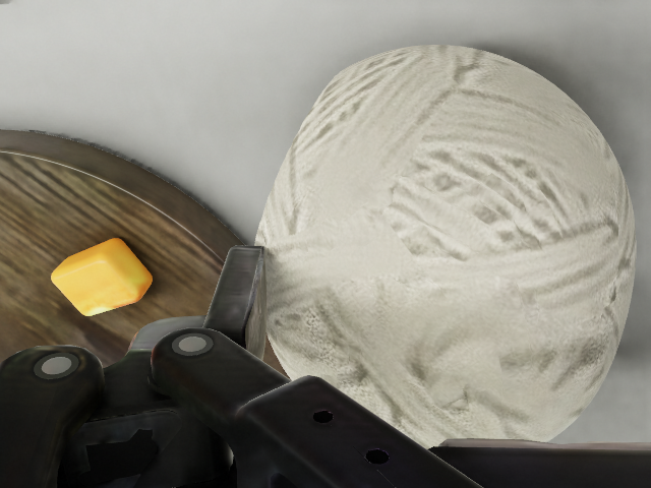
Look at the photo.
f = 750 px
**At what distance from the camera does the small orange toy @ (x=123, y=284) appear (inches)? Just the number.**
7.7

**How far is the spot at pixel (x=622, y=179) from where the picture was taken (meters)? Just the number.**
0.147

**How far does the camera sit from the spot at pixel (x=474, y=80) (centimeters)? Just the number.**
13.9

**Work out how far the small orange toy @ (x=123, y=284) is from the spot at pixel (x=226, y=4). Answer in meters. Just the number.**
0.075

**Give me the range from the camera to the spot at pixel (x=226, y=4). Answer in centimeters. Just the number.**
18.2

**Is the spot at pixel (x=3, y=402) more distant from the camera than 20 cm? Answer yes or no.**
No

